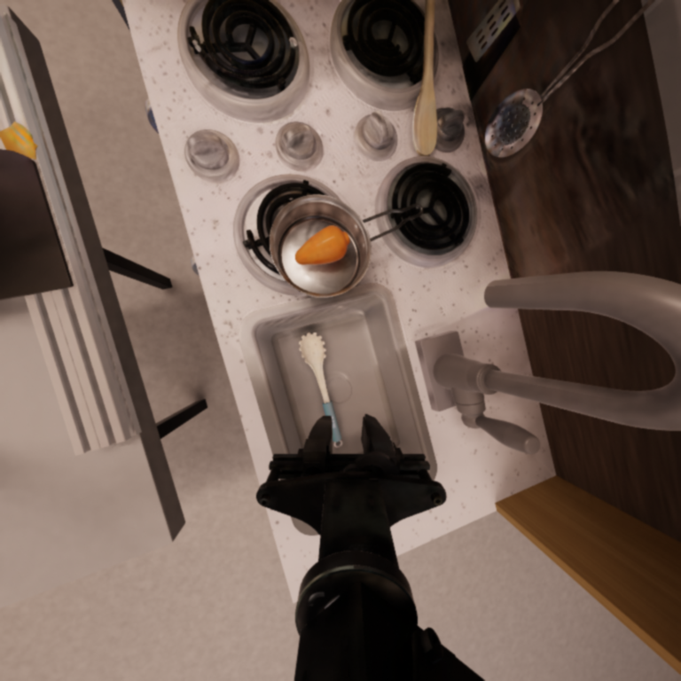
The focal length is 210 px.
* **the orange vegetable from gripper fingertips:** 16.8 cm
* **claw alignment to the silver pot seen at (310,279):** left: 3.8 cm; up: 12.9 cm
* **lateral correction for the cream utensil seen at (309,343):** left: 5.2 cm
* **fingertips to the wooden spatula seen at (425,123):** 36.4 cm
* **the stove knob seen at (379,124) left-right offset from the fingertips:** right: 3.9 cm
